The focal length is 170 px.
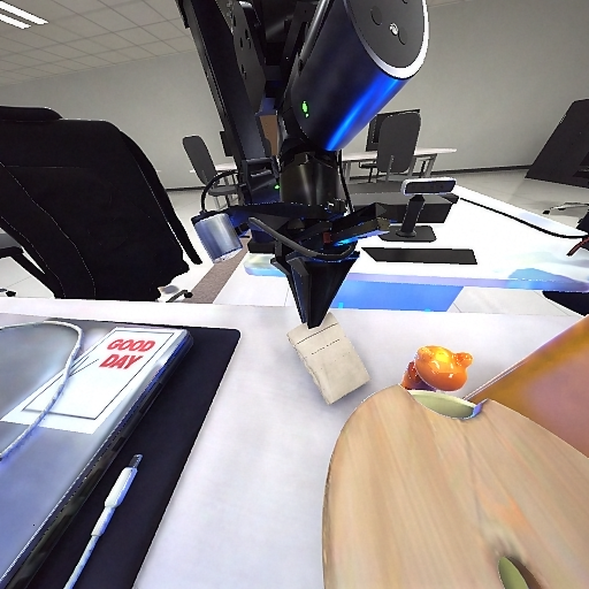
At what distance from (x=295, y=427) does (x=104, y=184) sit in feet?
3.065

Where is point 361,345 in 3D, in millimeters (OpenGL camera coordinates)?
(75, -57, -196)

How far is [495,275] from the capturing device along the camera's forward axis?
0.880 feet

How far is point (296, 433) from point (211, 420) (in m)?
0.074

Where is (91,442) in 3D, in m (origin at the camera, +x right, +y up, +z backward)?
(-0.144, -0.105, -0.124)

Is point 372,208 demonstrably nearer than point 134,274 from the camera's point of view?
Yes

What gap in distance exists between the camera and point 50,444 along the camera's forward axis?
0.125 metres

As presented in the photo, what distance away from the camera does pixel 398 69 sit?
0.295 feet

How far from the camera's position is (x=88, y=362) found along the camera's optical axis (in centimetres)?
17.4

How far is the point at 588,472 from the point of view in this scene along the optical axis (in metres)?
0.061

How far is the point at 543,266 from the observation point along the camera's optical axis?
0.909 feet

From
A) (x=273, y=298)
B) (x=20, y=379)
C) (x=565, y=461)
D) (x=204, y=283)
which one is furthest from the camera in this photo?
(x=204, y=283)

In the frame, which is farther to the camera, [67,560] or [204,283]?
[204,283]

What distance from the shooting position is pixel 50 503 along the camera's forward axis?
102 mm

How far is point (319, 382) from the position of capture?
149 mm

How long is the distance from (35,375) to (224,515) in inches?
8.75

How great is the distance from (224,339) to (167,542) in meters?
0.142

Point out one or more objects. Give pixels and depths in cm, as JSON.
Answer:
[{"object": "black mat", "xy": [144, 499], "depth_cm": 11.6}, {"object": "white charging cable", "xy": [123, 482], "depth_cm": 11.8}, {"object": "beige packet", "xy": [346, 367], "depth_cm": 15.8}, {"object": "laptop", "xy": [43, 480], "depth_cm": 11.0}]
